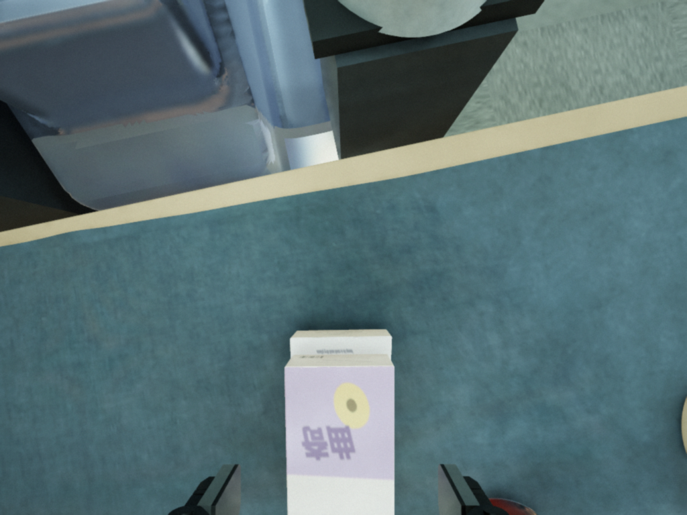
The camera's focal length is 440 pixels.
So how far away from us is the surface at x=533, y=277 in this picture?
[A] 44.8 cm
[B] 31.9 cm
B
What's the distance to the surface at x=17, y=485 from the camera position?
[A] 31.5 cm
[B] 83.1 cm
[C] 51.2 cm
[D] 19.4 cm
A
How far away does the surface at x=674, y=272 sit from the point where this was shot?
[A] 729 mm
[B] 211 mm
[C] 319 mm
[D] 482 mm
C
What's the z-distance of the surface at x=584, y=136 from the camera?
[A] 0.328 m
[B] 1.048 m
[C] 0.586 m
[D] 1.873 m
A
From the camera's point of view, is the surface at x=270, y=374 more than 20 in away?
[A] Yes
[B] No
B
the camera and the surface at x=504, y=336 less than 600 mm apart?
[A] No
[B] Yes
B
